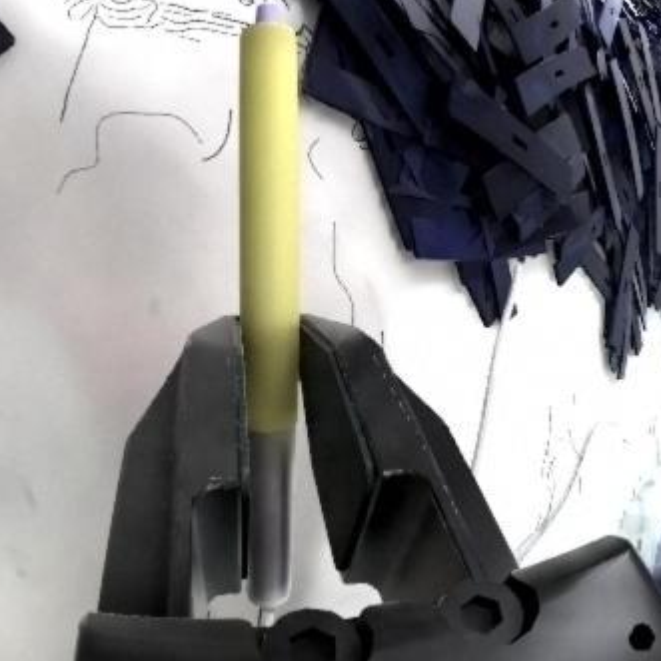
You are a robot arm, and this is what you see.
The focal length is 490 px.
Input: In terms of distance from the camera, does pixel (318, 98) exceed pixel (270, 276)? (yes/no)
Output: Yes.
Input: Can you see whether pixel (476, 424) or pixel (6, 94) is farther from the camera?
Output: pixel (476, 424)
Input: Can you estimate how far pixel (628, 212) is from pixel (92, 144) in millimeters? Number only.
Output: 362
